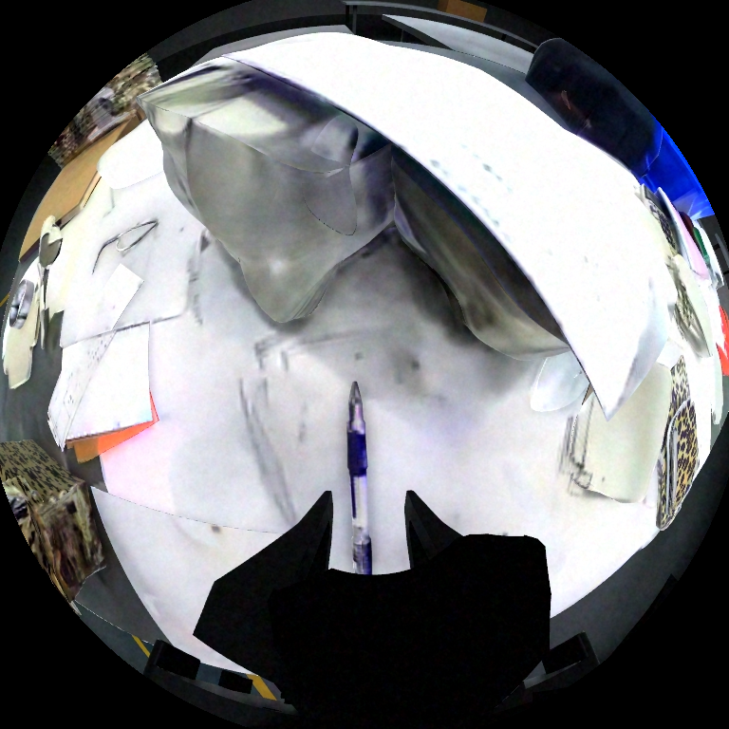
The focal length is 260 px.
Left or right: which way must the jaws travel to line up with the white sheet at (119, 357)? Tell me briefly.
Pretty sure it's left.

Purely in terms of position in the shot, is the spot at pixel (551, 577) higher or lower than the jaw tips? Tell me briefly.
The spot at pixel (551, 577) is lower in the shot.

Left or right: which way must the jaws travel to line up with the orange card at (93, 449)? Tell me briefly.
Pretty sure it's left.

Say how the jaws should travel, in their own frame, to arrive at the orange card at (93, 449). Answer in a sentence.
It's 26.1 cm left, 2.4 cm down and 2.4 cm forward in the gripper's frame.

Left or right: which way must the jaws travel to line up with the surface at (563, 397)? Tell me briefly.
Pretty sure it's right.

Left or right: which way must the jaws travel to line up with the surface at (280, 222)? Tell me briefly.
Pretty sure it's left.

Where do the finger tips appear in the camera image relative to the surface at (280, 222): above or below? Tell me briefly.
The finger tips appear below the surface at (280, 222) in the camera image.

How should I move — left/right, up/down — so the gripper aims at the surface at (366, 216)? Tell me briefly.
Jog 0.1 cm left and 13.4 cm up.

